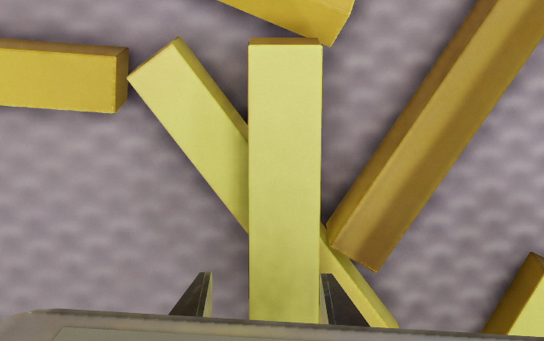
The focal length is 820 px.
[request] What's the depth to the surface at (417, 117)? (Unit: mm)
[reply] approximately 208 millimeters
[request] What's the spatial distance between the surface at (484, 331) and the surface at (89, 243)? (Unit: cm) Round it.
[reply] approximately 12 centimeters
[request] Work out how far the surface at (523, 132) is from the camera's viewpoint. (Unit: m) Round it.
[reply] approximately 0.23 meters
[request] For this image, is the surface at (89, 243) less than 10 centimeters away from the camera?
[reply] no
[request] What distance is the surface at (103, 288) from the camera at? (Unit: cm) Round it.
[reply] approximately 24 centimeters
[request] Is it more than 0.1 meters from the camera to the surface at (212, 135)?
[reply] yes
